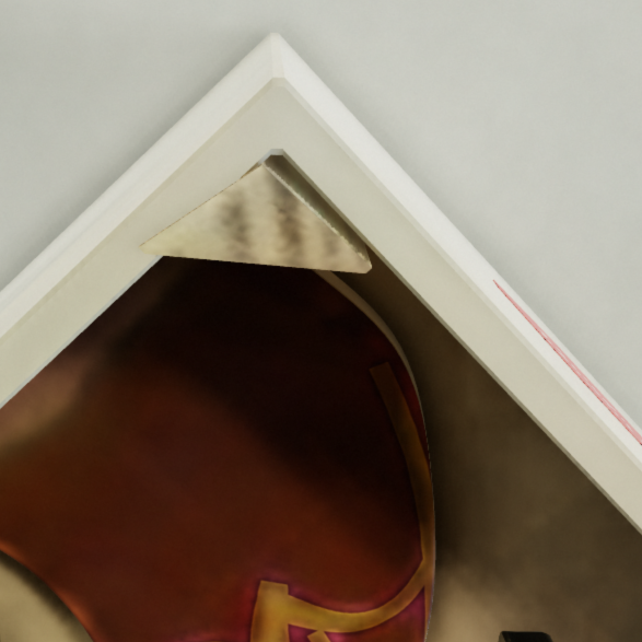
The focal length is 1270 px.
How much is the distance from the point at [557, 436] to the point at [116, 137]? Give it in millimeters. Just the number.
80
Along the viewing direction, how far away is the point at [116, 137]? Give it in millimeters. Just the number.
171
How far is the point at [412, 524] to the point at [243, 8]? Give it in millimeters. Just the number.
72
Judging from the image, how far is the point at [392, 540] from the point at [513, 150]? Give it in millimeters. Just the number.
55
